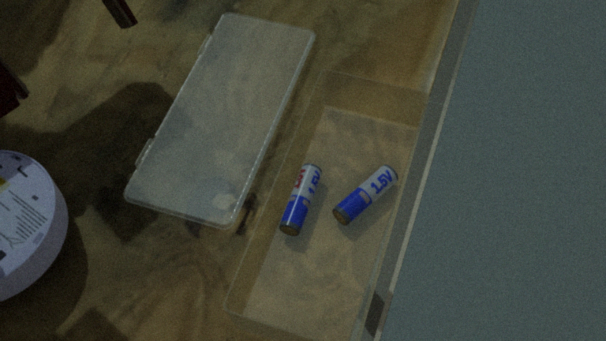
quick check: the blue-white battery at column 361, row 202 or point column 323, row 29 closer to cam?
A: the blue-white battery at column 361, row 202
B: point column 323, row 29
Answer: A
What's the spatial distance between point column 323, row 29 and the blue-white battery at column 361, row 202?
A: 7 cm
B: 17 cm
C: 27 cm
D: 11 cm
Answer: B
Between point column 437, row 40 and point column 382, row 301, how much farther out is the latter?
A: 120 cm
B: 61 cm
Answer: B
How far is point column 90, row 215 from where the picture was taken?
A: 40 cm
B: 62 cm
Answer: A
